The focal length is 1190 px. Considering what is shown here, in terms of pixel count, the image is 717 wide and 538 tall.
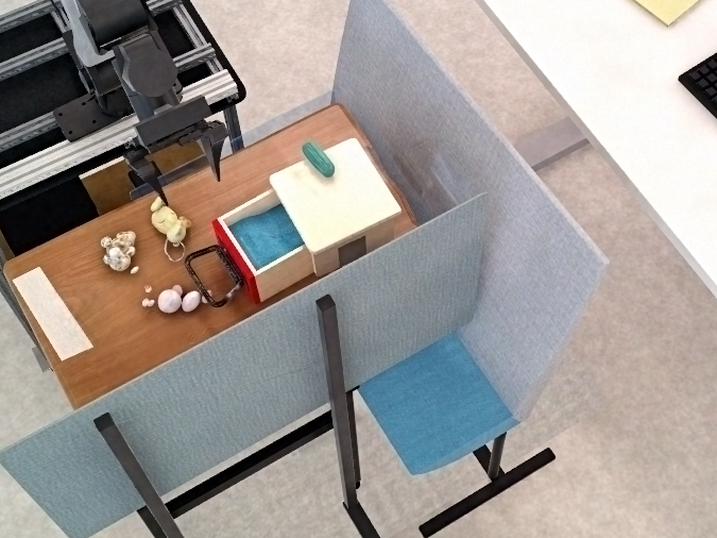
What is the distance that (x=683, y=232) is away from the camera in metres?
1.760

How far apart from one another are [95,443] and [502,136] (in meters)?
0.682

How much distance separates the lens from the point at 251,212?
1794mm

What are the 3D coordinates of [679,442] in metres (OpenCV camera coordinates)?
(0.642, 0.348, 2.358)

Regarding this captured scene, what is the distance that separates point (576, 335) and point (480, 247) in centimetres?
86.5

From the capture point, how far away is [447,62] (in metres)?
2.809

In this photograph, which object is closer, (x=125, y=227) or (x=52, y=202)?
(x=125, y=227)

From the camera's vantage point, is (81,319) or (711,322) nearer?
(81,319)

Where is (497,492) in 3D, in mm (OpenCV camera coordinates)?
(270, 434, 2310)

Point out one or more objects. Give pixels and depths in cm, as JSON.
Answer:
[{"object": "drawer", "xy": [282, 275], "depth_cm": 176.6}, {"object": "pale yellow plush toy", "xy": [175, 225], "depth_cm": 182.9}, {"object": "spotted plush toy", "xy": [119, 245], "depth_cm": 181.6}, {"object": "pale pink plush toy", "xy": [167, 304], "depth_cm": 177.4}]

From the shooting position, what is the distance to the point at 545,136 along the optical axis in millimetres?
2662

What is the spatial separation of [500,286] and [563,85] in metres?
0.350

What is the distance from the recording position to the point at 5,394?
2.455m

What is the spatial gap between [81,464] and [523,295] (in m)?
0.671

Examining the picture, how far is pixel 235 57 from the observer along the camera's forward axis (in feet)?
9.290

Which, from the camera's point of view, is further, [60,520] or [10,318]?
[10,318]

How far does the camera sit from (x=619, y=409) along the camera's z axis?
94.25 inches

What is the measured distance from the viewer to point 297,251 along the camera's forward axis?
68.33 inches
